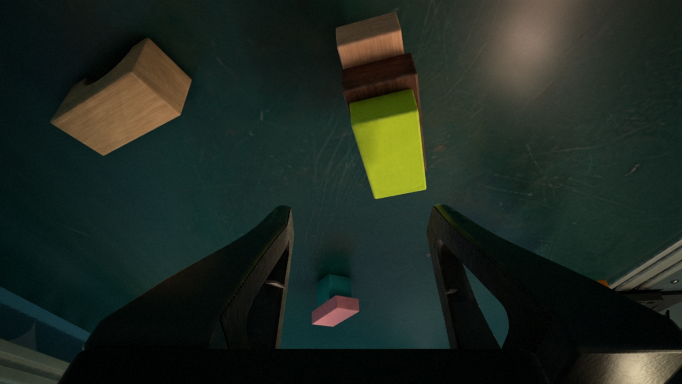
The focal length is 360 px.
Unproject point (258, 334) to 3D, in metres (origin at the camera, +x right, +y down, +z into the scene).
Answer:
(-0.024, 0.042, 0.105)

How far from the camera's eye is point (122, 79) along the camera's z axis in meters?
0.159

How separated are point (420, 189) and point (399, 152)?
2.8 cm

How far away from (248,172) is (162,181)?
0.209 ft

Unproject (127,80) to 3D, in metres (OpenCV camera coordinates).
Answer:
(-0.095, -0.050, 0.159)

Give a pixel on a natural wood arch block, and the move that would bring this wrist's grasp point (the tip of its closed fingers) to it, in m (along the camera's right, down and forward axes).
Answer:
[141, 84], offset (-0.098, -0.058, 0.031)

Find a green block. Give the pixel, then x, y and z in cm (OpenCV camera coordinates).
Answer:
[376,139], at (1.4, -2.0, 13.6)

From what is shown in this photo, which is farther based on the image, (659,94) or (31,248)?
(31,248)

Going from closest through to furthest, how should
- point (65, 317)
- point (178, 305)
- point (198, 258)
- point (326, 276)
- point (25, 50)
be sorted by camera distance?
point (178, 305) → point (25, 50) → point (198, 258) → point (326, 276) → point (65, 317)

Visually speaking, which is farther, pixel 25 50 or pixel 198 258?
pixel 198 258

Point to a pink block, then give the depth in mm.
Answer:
[345,307], 374 mm

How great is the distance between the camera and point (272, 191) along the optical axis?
27.8 cm

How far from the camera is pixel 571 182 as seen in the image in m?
0.288

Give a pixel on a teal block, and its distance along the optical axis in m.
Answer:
[331, 281], 0.399 m

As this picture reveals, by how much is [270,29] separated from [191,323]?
0.155 m

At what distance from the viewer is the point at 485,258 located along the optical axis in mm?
82

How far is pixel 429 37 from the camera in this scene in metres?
0.182

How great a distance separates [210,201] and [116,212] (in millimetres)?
78

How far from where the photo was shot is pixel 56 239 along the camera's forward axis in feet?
1.042

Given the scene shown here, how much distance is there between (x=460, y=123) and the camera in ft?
0.756

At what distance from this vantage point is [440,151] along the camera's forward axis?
0.251 meters
